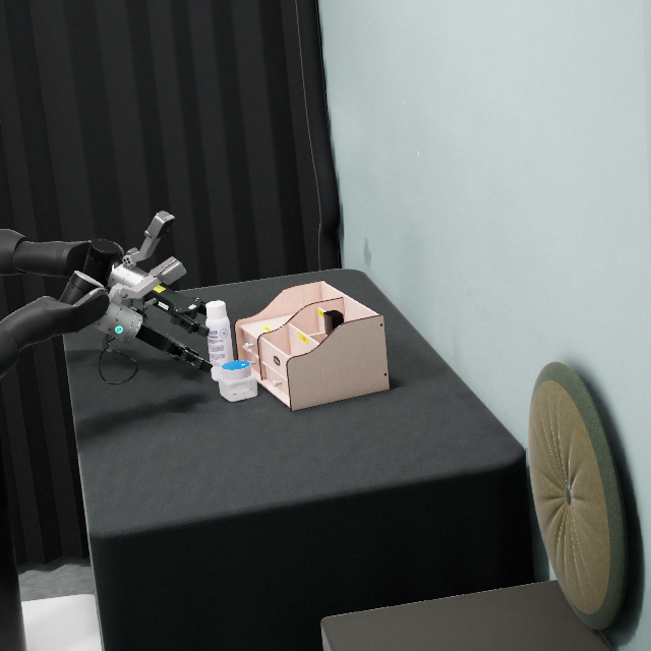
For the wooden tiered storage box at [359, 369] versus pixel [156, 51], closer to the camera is the wooden tiered storage box at [359, 369].
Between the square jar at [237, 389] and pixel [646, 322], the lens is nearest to pixel [646, 322].
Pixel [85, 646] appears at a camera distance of eleven feet.
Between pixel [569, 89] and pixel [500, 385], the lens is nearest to pixel [569, 89].
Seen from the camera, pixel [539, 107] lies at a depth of eight feet.
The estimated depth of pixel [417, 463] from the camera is nine feet.
